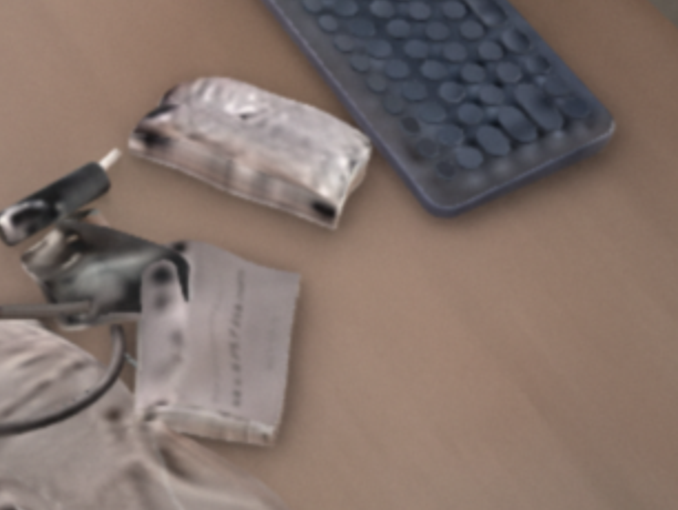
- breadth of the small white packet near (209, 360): 8 centimetres
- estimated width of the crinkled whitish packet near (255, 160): 6 centimetres
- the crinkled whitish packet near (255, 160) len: 12 centimetres
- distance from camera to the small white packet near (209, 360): 71 centimetres
